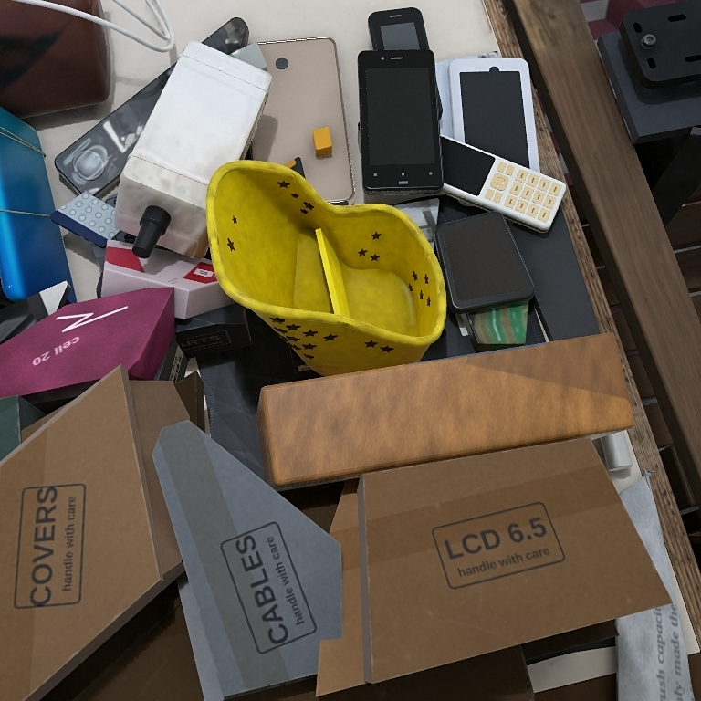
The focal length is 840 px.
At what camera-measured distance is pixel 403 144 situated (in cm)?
64.5

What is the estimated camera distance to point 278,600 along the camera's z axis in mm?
468

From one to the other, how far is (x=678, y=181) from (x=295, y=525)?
0.58 m

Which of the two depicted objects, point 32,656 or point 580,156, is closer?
point 32,656

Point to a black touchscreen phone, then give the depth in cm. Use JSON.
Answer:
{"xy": [388, 80], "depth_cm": 66.2}

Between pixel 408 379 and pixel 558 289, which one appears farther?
pixel 558 289

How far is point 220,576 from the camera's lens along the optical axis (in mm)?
469

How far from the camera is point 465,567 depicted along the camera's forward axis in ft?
1.45

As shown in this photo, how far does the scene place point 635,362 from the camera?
3.202 feet

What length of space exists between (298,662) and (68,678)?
0.432 feet

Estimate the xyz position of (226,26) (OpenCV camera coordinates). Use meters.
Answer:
(-0.103, -0.269, 0.697)

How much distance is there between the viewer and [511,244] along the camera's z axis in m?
0.63

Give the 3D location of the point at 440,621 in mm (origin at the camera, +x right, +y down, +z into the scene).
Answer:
(46, 138, 428)

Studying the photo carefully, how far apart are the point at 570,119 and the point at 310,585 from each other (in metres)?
0.46

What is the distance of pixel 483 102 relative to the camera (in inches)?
26.91

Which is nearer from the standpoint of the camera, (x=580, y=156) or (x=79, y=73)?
(x=79, y=73)

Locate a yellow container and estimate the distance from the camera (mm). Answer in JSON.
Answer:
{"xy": [313, 269], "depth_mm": 609}

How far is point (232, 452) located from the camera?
0.61m

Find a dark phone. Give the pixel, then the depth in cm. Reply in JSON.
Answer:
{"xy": [486, 266], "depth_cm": 62.5}

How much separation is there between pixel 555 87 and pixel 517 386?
0.35 m
